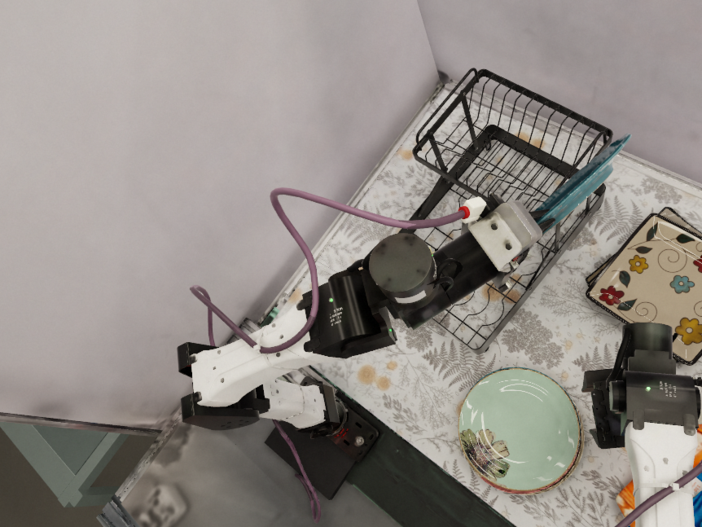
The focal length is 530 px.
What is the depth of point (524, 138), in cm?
115.3
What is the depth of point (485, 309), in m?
1.049
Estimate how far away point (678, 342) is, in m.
0.902
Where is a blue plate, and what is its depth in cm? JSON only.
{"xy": [599, 168], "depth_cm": 55.9}
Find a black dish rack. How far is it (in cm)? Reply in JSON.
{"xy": [469, 155], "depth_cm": 111.4}
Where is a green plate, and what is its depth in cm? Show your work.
Pixel: (510, 415)
Edges: (518, 368), (518, 491)
Apparent span = 491 - 368 = 123 px
True span ≈ 20.0 cm
Depth = focal length × true span / apparent span = 530 × 20.0 / 123 = 86.2 cm
